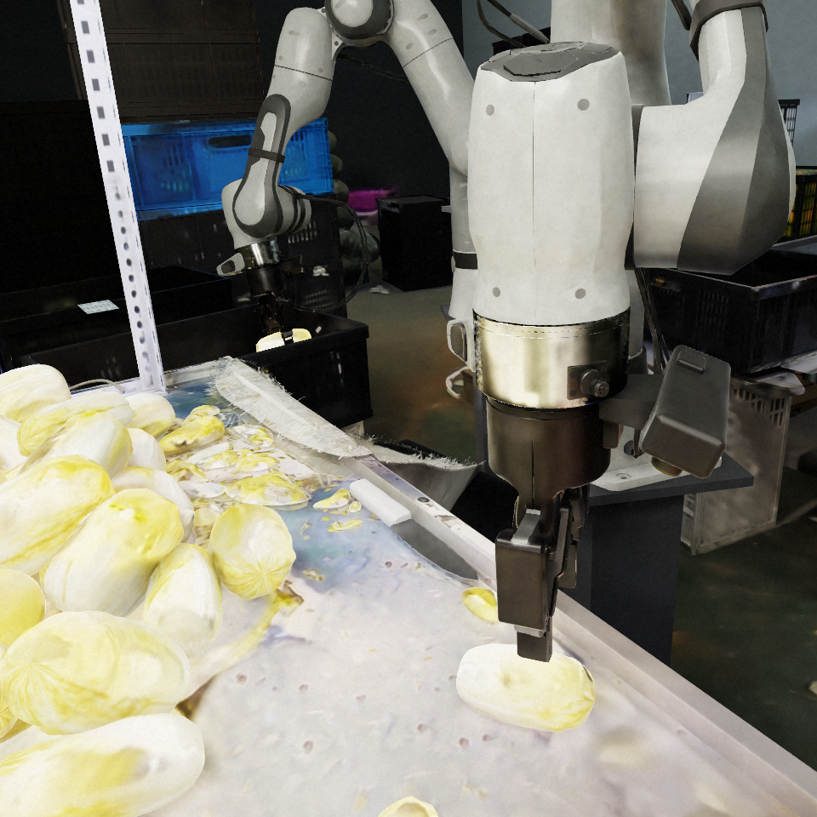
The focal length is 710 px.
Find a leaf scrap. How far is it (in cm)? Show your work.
Position in the image: (240, 490)
Opposite edges: (226, 488), (301, 488)
Size in the image = 301 - 226 = 75 px
True size ≈ 9.3 cm
Distance = focal length · true size / size in the image = 710 · 9.3 / 75 = 88.0 cm
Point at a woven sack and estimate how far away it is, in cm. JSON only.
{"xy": [288, 416], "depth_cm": 101.7}
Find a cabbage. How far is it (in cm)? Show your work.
Position in the image: (500, 680)
Opposite edges: (457, 672), (594, 701)
Size in the image = √((594 - 457)² + (701 - 672)²) = 140 px
True size ≈ 9.8 cm
Distance = focal length · true size / size in the image = 710 · 9.8 / 140 = 49.7 cm
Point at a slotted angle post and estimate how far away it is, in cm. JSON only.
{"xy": [117, 163], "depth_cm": 109.8}
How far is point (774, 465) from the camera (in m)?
2.129
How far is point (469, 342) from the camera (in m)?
0.423
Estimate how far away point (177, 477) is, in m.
0.892
